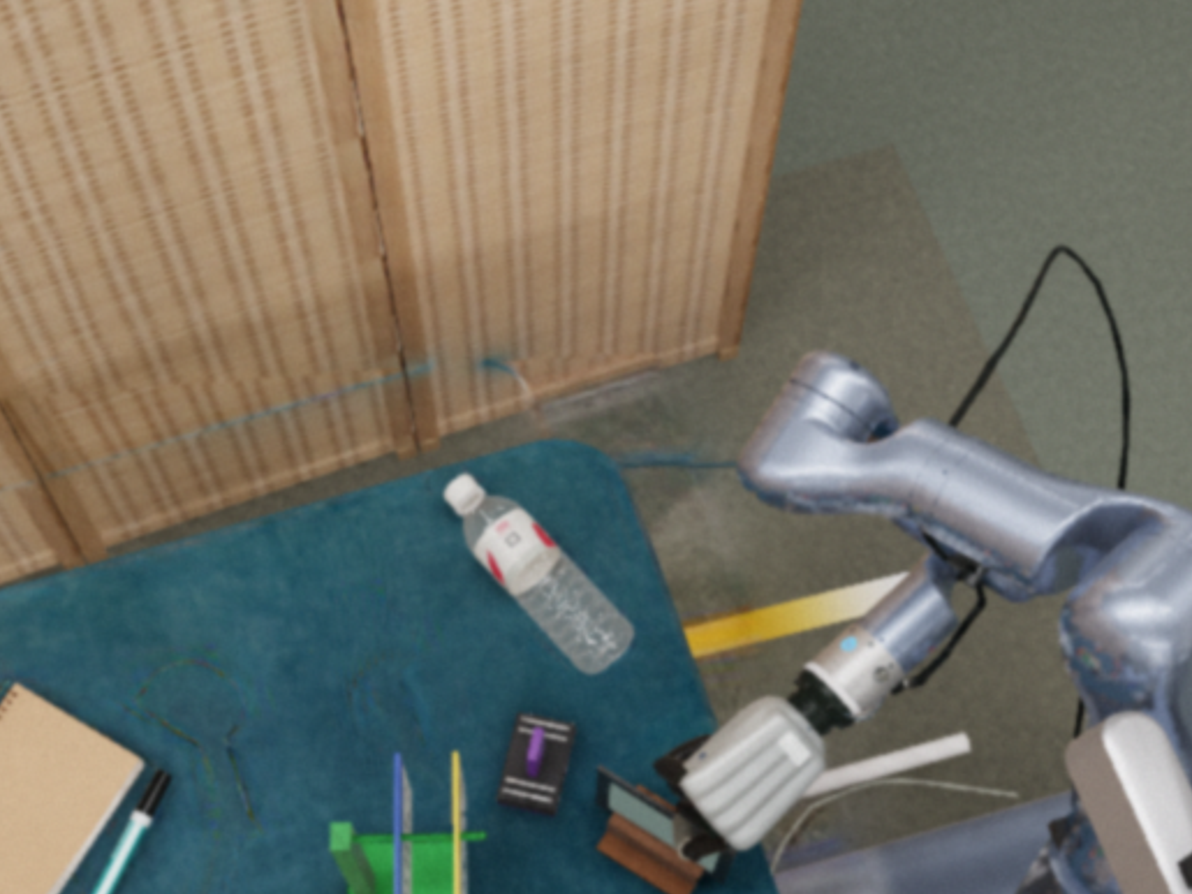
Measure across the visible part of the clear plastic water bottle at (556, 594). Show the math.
True span ≈ 20.7 cm
Edge pixels: (465, 497), (617, 659)
Apparent span = √((617 − 465)² + (659 − 497)²) = 222 px
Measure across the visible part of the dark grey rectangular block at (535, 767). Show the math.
True span ≈ 8.5 cm
Edge pixels: (525, 810), (547, 718)
Apparent span = √((547 − 525)² + (810 − 718)²) = 95 px
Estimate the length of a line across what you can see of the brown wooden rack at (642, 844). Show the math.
True span ≈ 9.1 cm
Edge pixels: (606, 830), (695, 886)
Apparent span = √((695 − 606)² + (886 − 830)²) = 105 px
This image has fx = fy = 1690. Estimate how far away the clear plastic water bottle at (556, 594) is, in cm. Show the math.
Distance = focal length × true span ÷ apparent span = 1690 × 20.7 ÷ 222 = 157.6 cm
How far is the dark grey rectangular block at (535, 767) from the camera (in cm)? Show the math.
Distance = focal length × true span ÷ apparent span = 1690 × 8.5 ÷ 95 = 151.2 cm
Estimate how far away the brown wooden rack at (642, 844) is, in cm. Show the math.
Distance = focal length × true span ÷ apparent span = 1690 × 9.1 ÷ 105 = 146.5 cm
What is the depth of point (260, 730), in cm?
156.0
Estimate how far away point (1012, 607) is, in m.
2.326
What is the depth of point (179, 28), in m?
1.588
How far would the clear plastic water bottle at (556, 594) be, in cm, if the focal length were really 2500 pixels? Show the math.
Distance = focal length × true span ÷ apparent span = 2500 × 20.7 ÷ 222 = 233.1 cm
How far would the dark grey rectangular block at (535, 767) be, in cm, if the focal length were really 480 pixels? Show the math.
Distance = focal length × true span ÷ apparent span = 480 × 8.5 ÷ 95 = 42.9 cm
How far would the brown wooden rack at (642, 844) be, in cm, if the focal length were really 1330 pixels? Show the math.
Distance = focal length × true span ÷ apparent span = 1330 × 9.1 ÷ 105 = 115.3 cm
